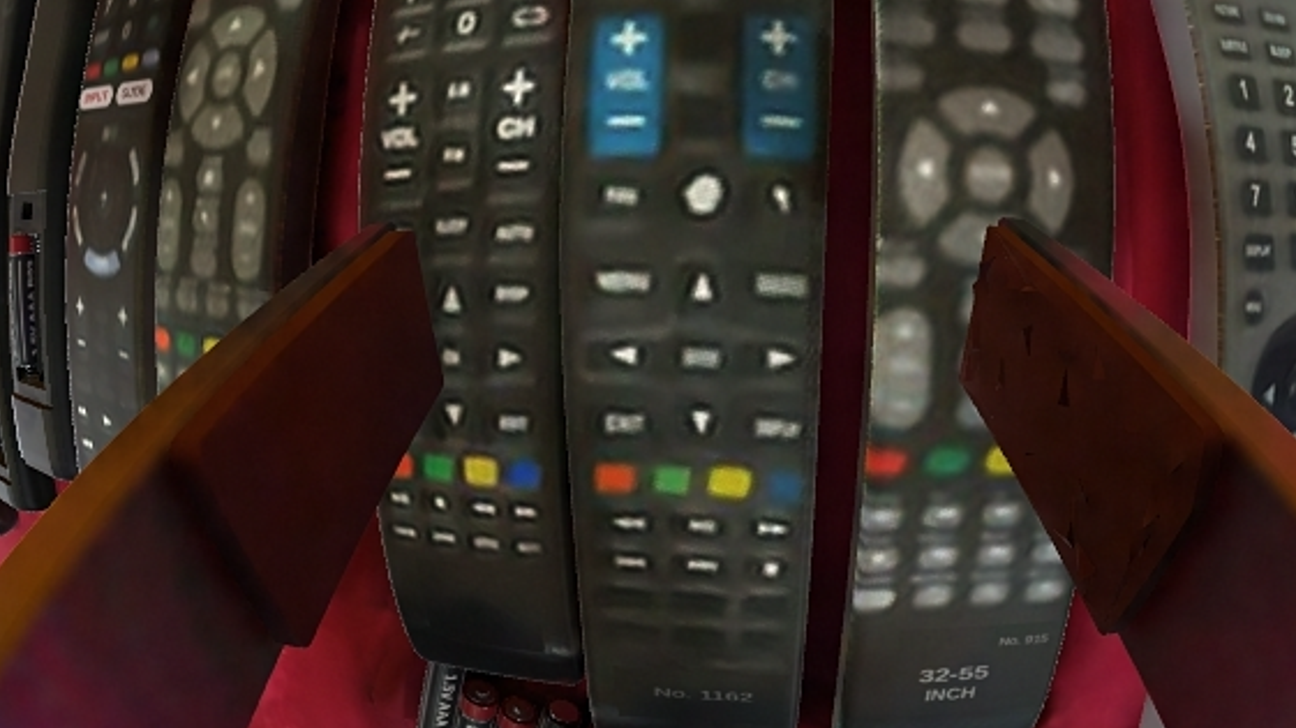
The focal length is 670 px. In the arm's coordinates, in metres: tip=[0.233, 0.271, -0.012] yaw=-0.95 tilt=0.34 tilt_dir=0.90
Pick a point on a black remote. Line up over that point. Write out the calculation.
Black remote: pixel (708, 223)
Going straight down, the gripper lands at: (716, 284)
Error right in the picture ≈ -0.002 m
Error up in the picture ≈ 0.010 m
Picture right, in the arm's axes = (cos(yaw), sin(yaw)) = (cos(-0.95), sin(-0.95)) = (0.582, -0.813)
Picture up, in the arm's axes = (-sin(yaw), cos(yaw)) = (0.813, 0.582)
Move = error right × picture right + error up × picture up = -0.002 × (0.582, -0.813) + 0.010 × (0.813, 0.582) = (0.007, 0.007) m
Goal = tip + move = (0.233, 0.271) + (0.007, 0.007) = (0.240, 0.278) m
Distance to move = √(0.007² + 0.007²) = 0.010 m
Lined up to begin with (within 0.02 m)? 0.010 < 0.02, so yes
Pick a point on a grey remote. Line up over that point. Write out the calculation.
Grey remote: pixel (1253, 31)
Going straight down, the gripper lands at: (716, 284)
Error right in the picture ≈ 0.104 m
Error up in the picture ≈ 0.054 m
Picture right, in the arm's axes = (cos(yaw), sin(yaw)) = (cos(-0.95), sin(-0.95)) = (0.582, -0.813)
Picture up, in the arm's axes = (-sin(yaw), cos(yaw)) = (0.813, 0.582)
Move = error right × picture right + error up × picture up = 0.104 × (0.582, -0.813) + 0.054 × (0.813, 0.582) = (0.104, -0.053) m
Goal = tip + move = (0.233, 0.271) + (0.104, -0.053) = (0.337, 0.218) m
Distance to move = √(0.104² + (-0.053)²) = 0.117 m
Lined up to begin with (within 0.02 m)? 0.117 ≥ 0.02, so no
